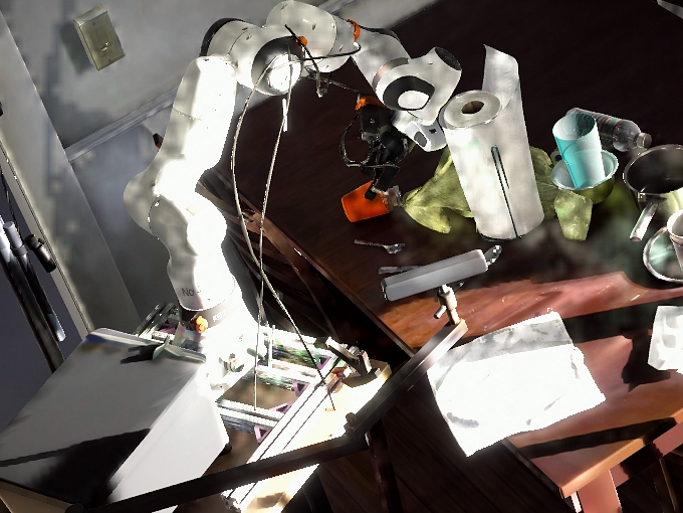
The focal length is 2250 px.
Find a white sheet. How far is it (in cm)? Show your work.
Location: (491, 384)
Endpoints: (441, 412), (581, 353)
Span in the image = sqrt((581 - 441)^2 + (412 - 353)^2) = 152 px
True span: about 28.2 cm
Depth = focal length * true span / span in the image = 2250 * 28.2 / 152 = 417.4 cm
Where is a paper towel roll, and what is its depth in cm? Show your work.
Location: (471, 163)
Endpoints: (449, 149), (527, 136)
Span in the image = sqrt((527 - 449)^2 + (149 - 136)^2) = 79 px
True span: about 15.6 cm
Depth = focal length * true span / span in the image = 2250 * 15.6 / 79 = 444.3 cm
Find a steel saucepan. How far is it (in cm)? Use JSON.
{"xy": [664, 189], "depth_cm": 446.5}
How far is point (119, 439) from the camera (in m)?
3.963
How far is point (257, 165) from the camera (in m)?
4.948
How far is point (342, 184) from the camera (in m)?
4.801
